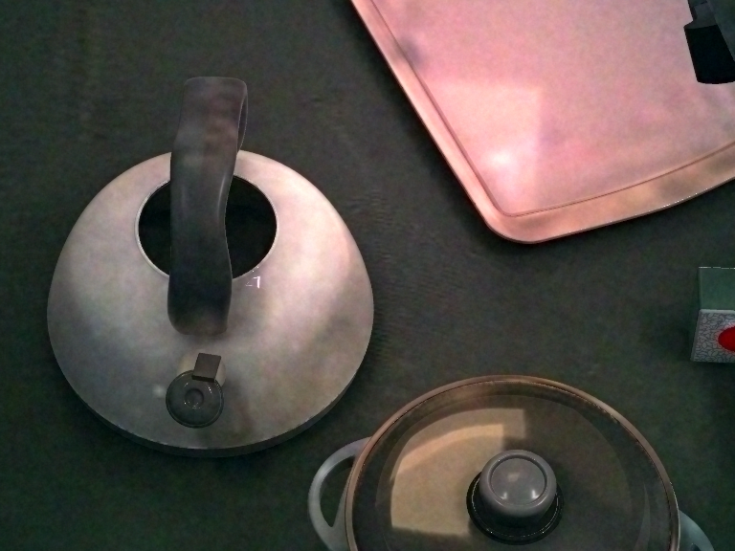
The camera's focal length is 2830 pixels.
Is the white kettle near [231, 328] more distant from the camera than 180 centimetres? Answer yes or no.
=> No
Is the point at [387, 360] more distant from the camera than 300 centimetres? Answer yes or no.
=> No
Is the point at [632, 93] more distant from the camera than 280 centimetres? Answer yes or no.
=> No
